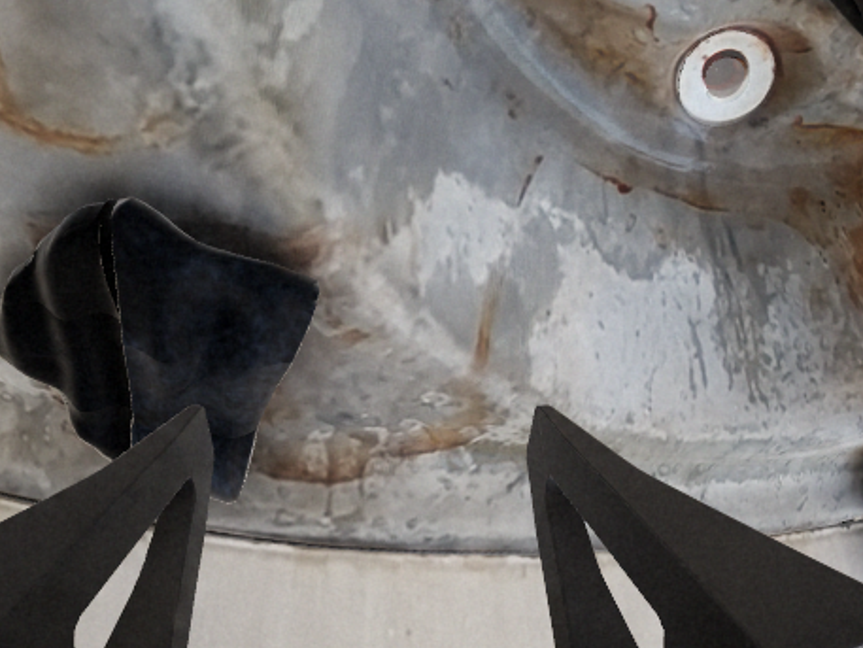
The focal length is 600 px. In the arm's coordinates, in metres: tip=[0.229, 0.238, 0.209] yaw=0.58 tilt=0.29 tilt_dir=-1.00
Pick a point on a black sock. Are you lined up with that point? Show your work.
Black sock: pixel (216, 320)
Where the gripper would land: (371, 122)
Gap right in the image ≈ -0.045 m
Gap up in the image ≈ -0.025 m
Image right, in the arm's axes = (cos(yaw), sin(yaw)) = (cos(0.58), sin(0.58)) = (0.836, 0.548)
Image up, in the arm's axes = (-sin(yaw), cos(yaw)) = (-0.548, 0.836)
Move = gap right × image right + gap up × image up = -0.045 × (0.836, 0.548) + (-0.025) × (-0.548, 0.836) = (-0.024, -0.046) m
New position = tip + move = (0.229, 0.238) + (-0.024, -0.046) = (0.205, 0.192) m
Length of the move = √((-0.024)² + (-0.046)²) = 0.052 m
Lined up (within 0.02 m)? 0.052 ≥ 0.02, so no
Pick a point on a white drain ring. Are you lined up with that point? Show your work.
White drain ring: pixel (724, 48)
Where the gripper would land: (371, 122)
Gap right in the image ≈ 0.193 m
Gap up in the image ≈ -0.002 m
Image right, in the arm's axes = (cos(yaw), sin(yaw)) = (cos(0.58), sin(0.58)) = (0.836, 0.548)
Image up, in the arm's axes = (-sin(yaw), cos(yaw)) = (-0.548, 0.836)
Move = gap right × image right + gap up × image up = 0.193 × (0.836, 0.548) + (-0.002) × (-0.548, 0.836) = (0.162, 0.104) m
New position = tip + move = (0.229, 0.238) + (0.162, 0.104) = (0.391, 0.342) m
Length of the move = √(0.162² + 0.104²) = 0.193 m
Lined up (within 0.02 m)? 0.193 ≥ 0.02, so no
